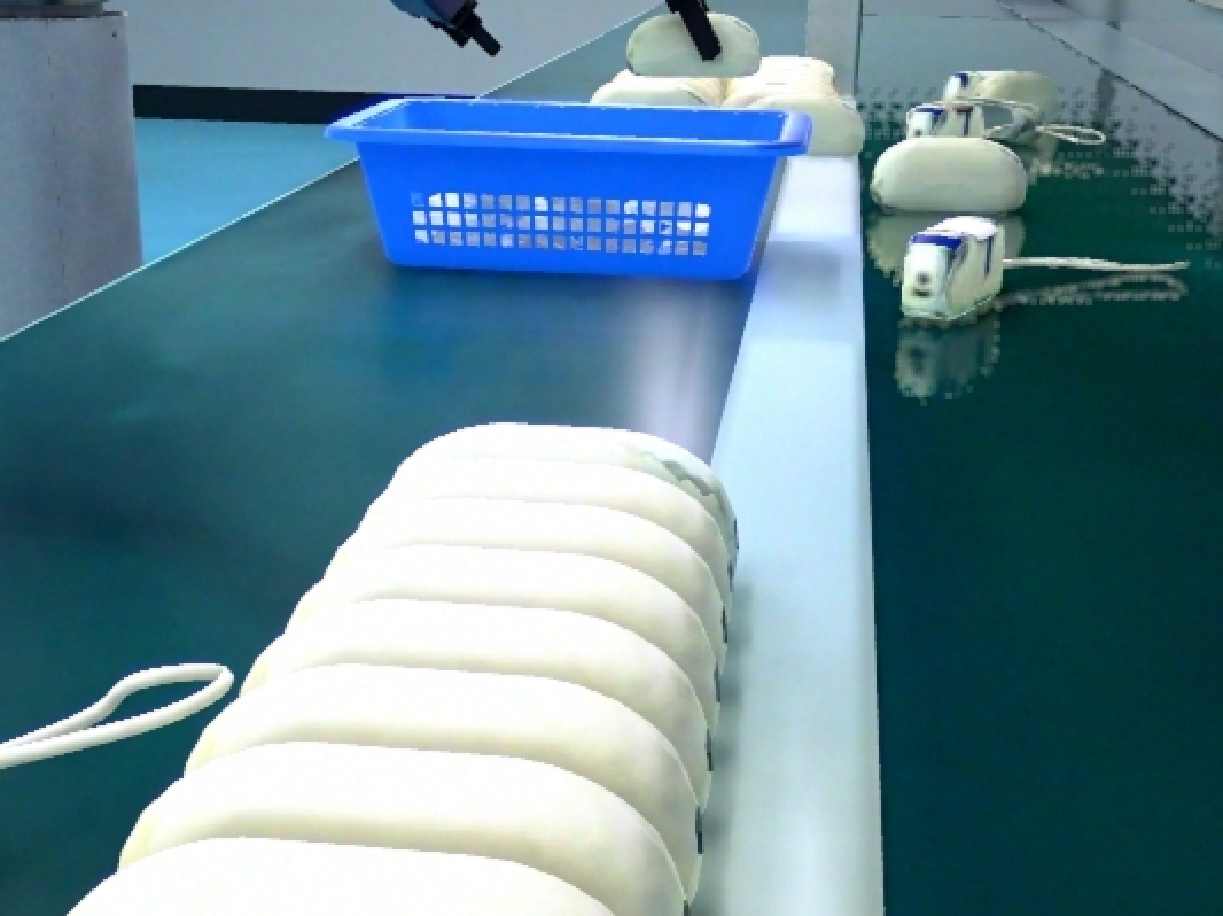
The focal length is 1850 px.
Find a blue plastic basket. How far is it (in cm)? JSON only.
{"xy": [645, 166], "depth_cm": 88.3}
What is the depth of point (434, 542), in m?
0.41
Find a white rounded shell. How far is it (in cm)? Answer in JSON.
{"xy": [673, 53], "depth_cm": 129.5}
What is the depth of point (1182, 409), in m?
0.70
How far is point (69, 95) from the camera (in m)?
1.45
